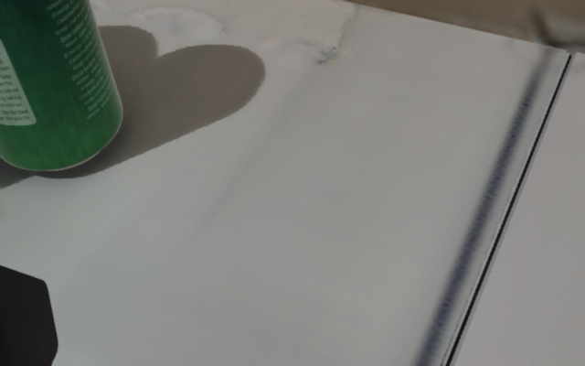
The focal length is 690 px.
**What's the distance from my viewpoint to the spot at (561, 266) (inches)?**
11.6

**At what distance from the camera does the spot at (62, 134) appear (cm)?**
32.1

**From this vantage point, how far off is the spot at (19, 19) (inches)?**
10.9

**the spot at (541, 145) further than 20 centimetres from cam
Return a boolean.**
true

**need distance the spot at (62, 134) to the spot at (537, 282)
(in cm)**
22.0

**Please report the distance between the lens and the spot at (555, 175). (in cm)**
32.9

